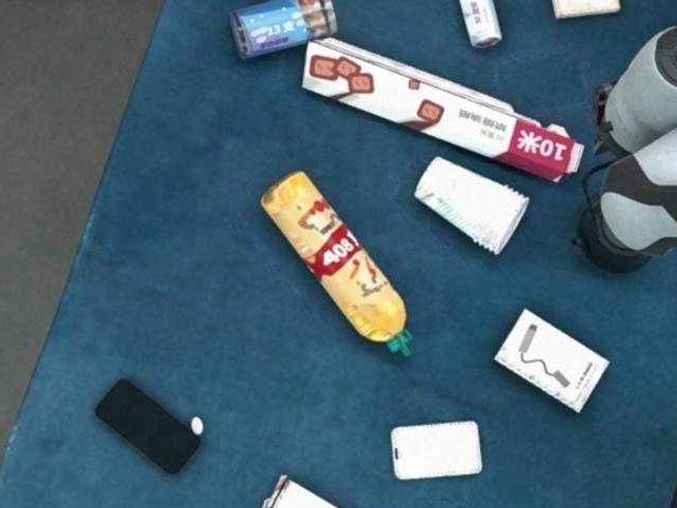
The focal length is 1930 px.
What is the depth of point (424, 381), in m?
2.15
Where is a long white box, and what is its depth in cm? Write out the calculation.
Position in the image: (384, 91)
Edge pixels: (305, 57), (578, 160)
Span in the image = √((578 − 305)² + (160 − 57)²) = 292 px
True span ≈ 33.0 cm
Depth = focal length × true span / span in the image = 1930 × 33.0 / 292 = 218.1 cm
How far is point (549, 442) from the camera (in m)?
2.15
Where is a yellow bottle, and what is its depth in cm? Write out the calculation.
Position in the image: (318, 245)
Edge pixels: (278, 181), (394, 335)
Span in the image = √((394 − 278)² + (335 − 181)²) = 193 px
True span ≈ 21.2 cm
Depth = focal length × true span / span in the image = 1930 × 21.2 / 193 = 212.0 cm
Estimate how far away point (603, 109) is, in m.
2.08
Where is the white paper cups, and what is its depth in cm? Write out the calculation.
Position in the image: (464, 210)
Edge pixels: (455, 225), (482, 177)
Span in the image = √((482 − 455)² + (225 − 177)²) = 55 px
True span ≈ 6.2 cm
Depth = focal length × true span / span in the image = 1930 × 6.2 / 55 = 217.6 cm
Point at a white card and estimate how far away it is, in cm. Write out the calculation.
Position in the image: (454, 443)
Edge pixels: (434, 424), (438, 476)
Span in the image = √((438 − 434)² + (476 − 424)²) = 52 px
True span ≈ 5.7 cm
Depth = focal length × true span / span in the image = 1930 × 5.7 / 52 = 211.6 cm
